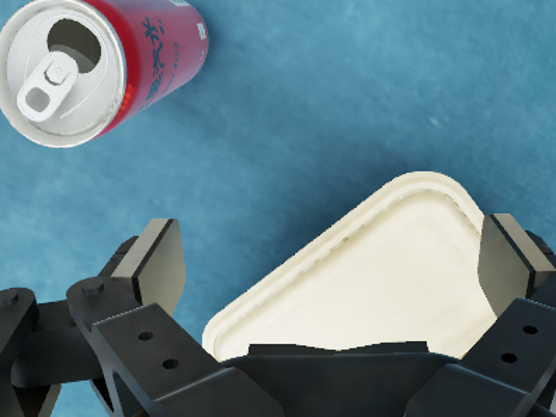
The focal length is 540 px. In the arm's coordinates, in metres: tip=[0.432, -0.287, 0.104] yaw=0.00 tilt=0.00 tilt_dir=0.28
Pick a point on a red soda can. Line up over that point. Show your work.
Red soda can: pixel (114, 55)
Going straight down, the gripper lands at: (324, 115)
Gap right in the picture ≈ -0.072 m
Gap up in the picture ≈ 0.053 m
Picture right, in the arm's axes = (cos(yaw), sin(yaw)) = (cos(0.00), sin(0.00)) = (1.000, 0.000)
Picture up, in the arm's axes = (-sin(yaw), cos(yaw)) = (0.000, 1.000)
Move = gap right * picture right + gap up * picture up = -0.072 * (1.000, 0.000) + 0.053 * (0.000, 1.000) = (-0.072, 0.053) m
New position = tip + move = (0.432, -0.287) + (-0.072, 0.053) = (0.360, -0.234) m
Distance to move = sqrt((-0.072)^2 + 0.053^2) = 0.089 m
Lined up before the move (within 0.02 m)? 0.089 >= 0.02, so no
